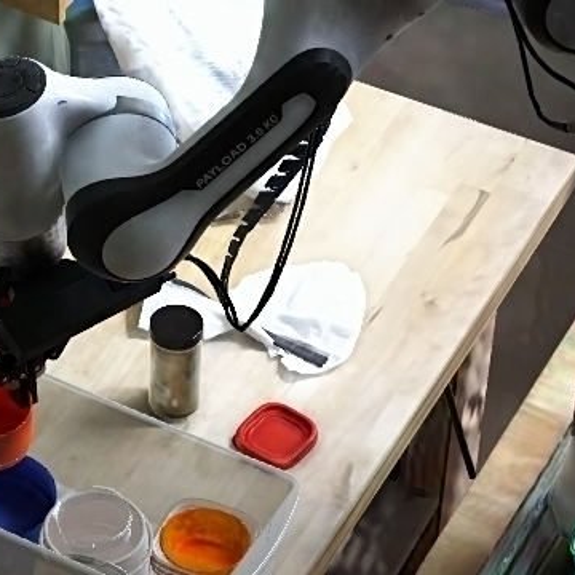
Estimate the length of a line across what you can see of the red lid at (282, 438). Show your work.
Real size ≈ 6.7 cm
Edges: (246, 420), (309, 451)
Size in pixels = √((309 - 246)² + (451 - 420)²) = 70 px
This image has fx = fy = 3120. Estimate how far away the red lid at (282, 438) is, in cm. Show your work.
Distance from the camera = focal length · real size / size in pixels = 3120 · 6.7 / 70 = 298.6 cm
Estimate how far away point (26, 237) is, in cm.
249.4
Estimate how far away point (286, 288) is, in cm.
300.0
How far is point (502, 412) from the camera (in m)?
3.752
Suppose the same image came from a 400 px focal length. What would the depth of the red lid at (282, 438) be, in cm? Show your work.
Distance from the camera = focal length · real size / size in pixels = 400 · 6.7 / 70 = 38.3 cm
